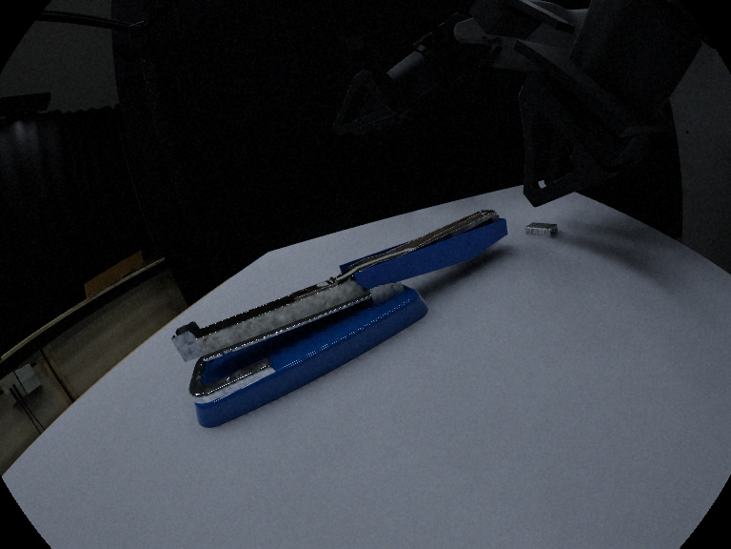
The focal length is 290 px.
A straight line from the spot at pixel (305, 468) to the blue stapler at (249, 342) would be 6.7cm long.
The spot at pixel (492, 393) and the spot at pixel (332, 136) are 129.2cm apart.
The vector from the spot at pixel (503, 47) to the spot at pixel (253, 458) has a length of 43.9cm.
Between the spot at pixel (482, 165) and the blue stapler at (249, 342), the object deeper in the scene is the spot at pixel (482, 165).
